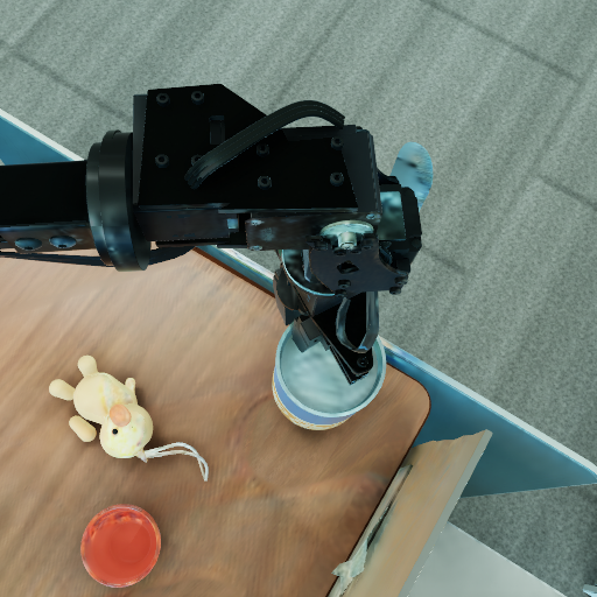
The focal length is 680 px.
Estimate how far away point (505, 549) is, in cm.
111.4
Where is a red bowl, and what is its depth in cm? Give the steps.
Position in the image: (121, 563)
Edge pixels: (93, 517), (149, 573)
Apparent span = √((149 − 93)² + (573 − 517)²) = 79 px
True span ≈ 4.7 cm
Distance from the camera = focal length × true span ÷ apparent span = 680 × 4.7 ÷ 79 = 40.5 cm
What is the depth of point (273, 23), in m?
1.412
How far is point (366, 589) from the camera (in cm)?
34.5
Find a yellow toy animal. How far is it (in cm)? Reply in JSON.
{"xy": [134, 434], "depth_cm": 43.2}
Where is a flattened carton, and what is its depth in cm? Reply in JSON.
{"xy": [406, 549], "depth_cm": 31.1}
